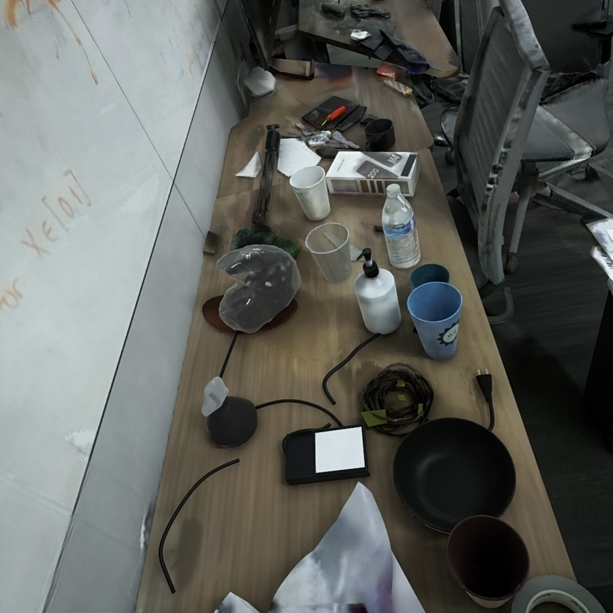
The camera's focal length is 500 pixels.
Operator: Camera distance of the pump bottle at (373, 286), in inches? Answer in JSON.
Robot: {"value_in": 35.1}
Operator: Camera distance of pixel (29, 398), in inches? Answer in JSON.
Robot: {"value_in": 25.4}
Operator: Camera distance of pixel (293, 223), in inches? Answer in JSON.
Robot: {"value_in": 50.7}
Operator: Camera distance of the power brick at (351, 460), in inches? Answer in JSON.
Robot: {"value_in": 31.6}
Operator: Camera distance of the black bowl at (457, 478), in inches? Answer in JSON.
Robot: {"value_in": 30.0}
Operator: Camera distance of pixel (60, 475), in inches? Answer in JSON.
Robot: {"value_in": 26.5}
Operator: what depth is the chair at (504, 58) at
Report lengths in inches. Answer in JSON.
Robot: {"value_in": 39.4}
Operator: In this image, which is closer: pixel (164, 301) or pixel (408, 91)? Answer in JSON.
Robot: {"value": "pixel (164, 301)"}
